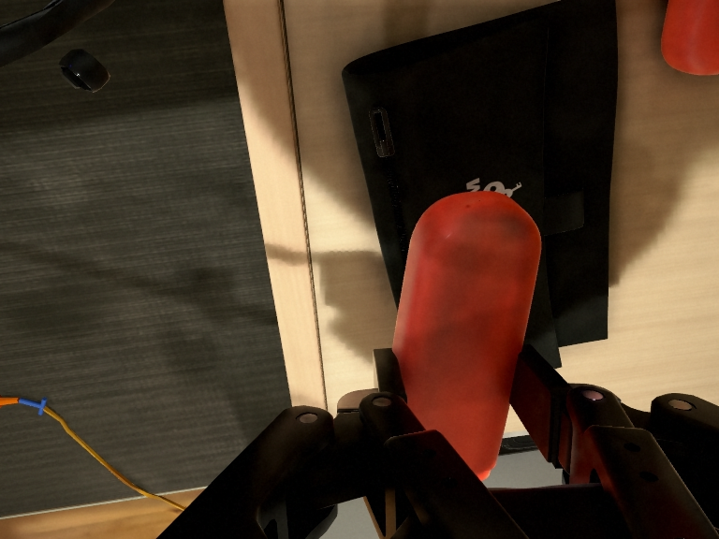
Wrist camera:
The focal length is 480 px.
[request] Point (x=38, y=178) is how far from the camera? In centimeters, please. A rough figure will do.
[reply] It's roughly 87 cm from the lens.
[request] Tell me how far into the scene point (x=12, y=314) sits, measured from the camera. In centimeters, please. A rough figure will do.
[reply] Around 101 cm.
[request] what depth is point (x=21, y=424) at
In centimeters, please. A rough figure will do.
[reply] About 117 cm from the camera.
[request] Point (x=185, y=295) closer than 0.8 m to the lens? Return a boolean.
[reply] false
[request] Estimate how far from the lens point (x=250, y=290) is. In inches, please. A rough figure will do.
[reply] The depth is 41 in.
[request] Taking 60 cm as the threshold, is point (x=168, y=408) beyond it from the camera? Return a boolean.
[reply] true
